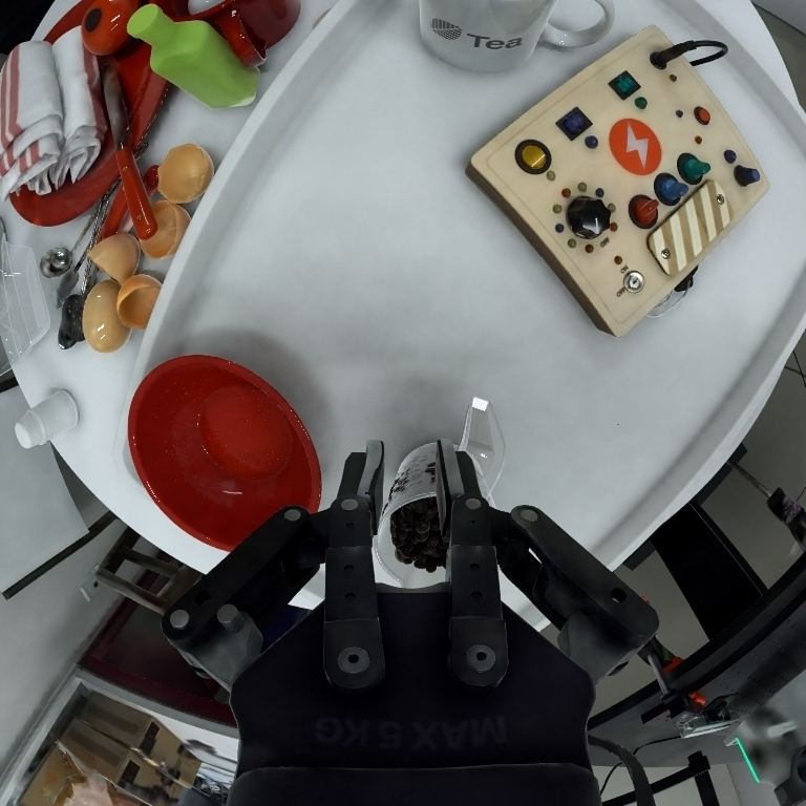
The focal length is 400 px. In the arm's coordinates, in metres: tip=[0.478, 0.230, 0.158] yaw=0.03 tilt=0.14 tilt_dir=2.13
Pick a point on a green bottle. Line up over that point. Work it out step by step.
Green bottle: pixel (183, 59)
Spot straight below the gripper: (419, 371)
Offset right in the picture ~ -0.133 m
Offset up in the picture ~ 0.212 m
Picture right, in the arm's axes = (cos(yaw), sin(yaw)) = (cos(0.03), sin(0.03)) = (1.000, 0.030)
Picture up, in the arm's axes = (-sin(yaw), cos(yaw)) = (-0.030, 1.000)
Move = offset right * picture right + offset up * picture up = -0.133 * (1.000, 0.030) + 0.212 * (-0.030, 1.000) = (-0.139, 0.208) m
New position = tip + move = (0.478, 0.230) + (-0.139, 0.208) = (0.339, 0.438) m
Distance to move = sqrt((-0.139)**2 + 0.208**2) = 0.250 m
Lined up already (within 0.02 m)? 0.250 >= 0.02, so no
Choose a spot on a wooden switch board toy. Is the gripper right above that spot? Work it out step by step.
Wooden switch board toy: pixel (624, 167)
Spot straight below the gripper: (419, 371)
Offset right in the picture ~ 0.131 m
Offset up in the picture ~ 0.150 m
Picture right, in the arm's axes = (cos(yaw), sin(yaw)) = (cos(0.03), sin(0.03)) = (1.000, 0.030)
Picture up, in the arm's axes = (-sin(yaw), cos(yaw)) = (-0.030, 1.000)
Move = offset right * picture right + offset up * picture up = 0.131 * (1.000, 0.030) + 0.150 * (-0.030, 1.000) = (0.127, 0.154) m
New position = tip + move = (0.478, 0.230) + (0.127, 0.154) = (0.605, 0.384) m
Distance to move = sqrt(0.127**2 + 0.154**2) = 0.200 m
Lined up (within 0.02 m)? 0.200 >= 0.02, so no
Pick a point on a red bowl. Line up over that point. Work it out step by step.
Red bowl: pixel (179, 431)
Spot straight below the gripper: (419, 371)
Offset right in the picture ~ -0.200 m
Offset up in the picture ~ -0.050 m
Picture right, in the arm's axes = (cos(yaw), sin(yaw)) = (cos(0.03), sin(0.03)) = (1.000, 0.030)
Picture up, in the arm's axes = (-sin(yaw), cos(yaw)) = (-0.030, 1.000)
Move = offset right * picture right + offset up * picture up = -0.200 * (1.000, 0.030) + (-0.050) * (-0.030, 1.000) = (-0.199, -0.056) m
New position = tip + move = (0.478, 0.230) + (-0.199, -0.056) = (0.279, 0.174) m
Distance to move = sqrt((-0.199)**2 + (-0.056)**2) = 0.207 m
Lined up already (within 0.02 m)? 0.207 >= 0.02, so no
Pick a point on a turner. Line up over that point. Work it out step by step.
Turner: pixel (67, 283)
Spot straight below the gripper: (419, 371)
Offset right in the picture ~ -0.337 m
Offset up in the picture ~ 0.088 m
Picture right, in the arm's axes = (cos(yaw), sin(yaw)) = (cos(0.03), sin(0.03)) = (1.000, 0.030)
Picture up, in the arm's axes = (-sin(yaw), cos(yaw)) = (-0.030, 1.000)
Move = offset right * picture right + offset up * picture up = -0.337 * (1.000, 0.030) + 0.088 * (-0.030, 1.000) = (-0.340, 0.078) m
New position = tip + move = (0.478, 0.230) + (-0.340, 0.078) = (0.138, 0.308) m
Distance to move = sqrt((-0.340)**2 + 0.078**2) = 0.349 m
Lined up already (within 0.02 m)? 0.349 >= 0.02, so no
